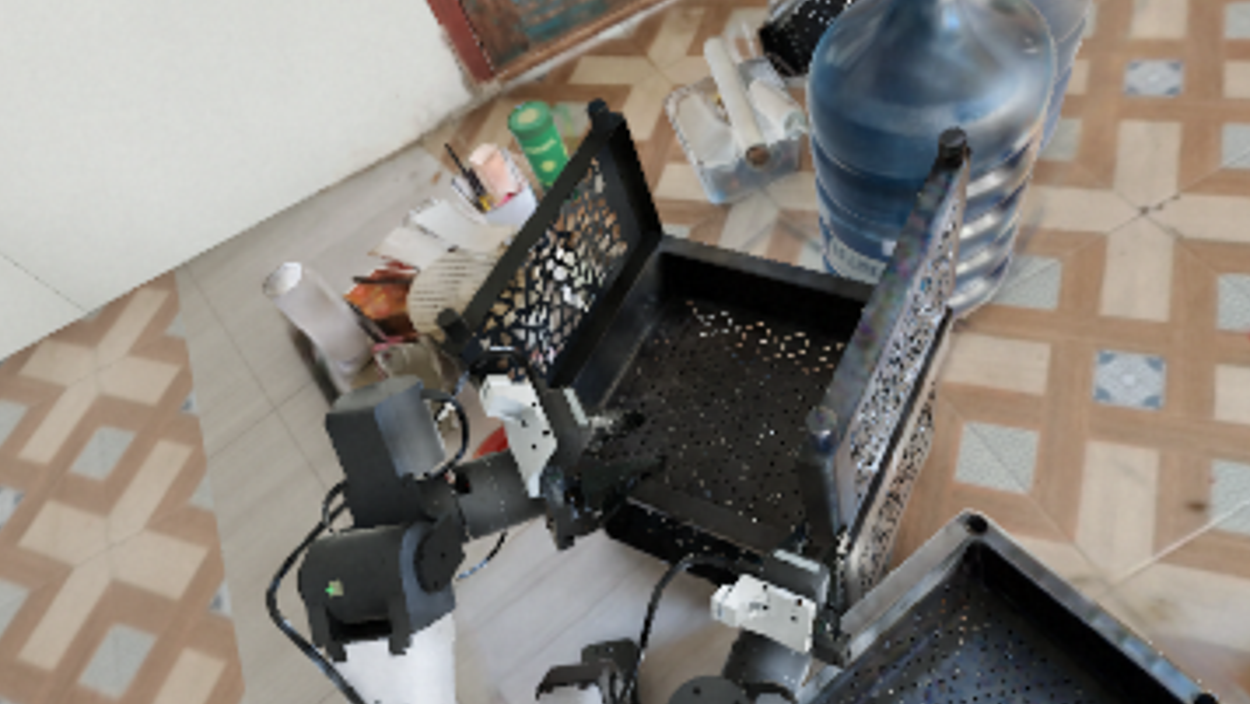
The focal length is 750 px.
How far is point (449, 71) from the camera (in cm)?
144.1
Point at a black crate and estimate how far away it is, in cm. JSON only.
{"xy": [1003, 576], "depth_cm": 79.3}
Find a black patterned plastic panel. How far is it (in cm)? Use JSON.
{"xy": [821, 481], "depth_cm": 50.0}
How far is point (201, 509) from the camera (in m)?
1.193
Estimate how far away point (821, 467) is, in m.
0.481
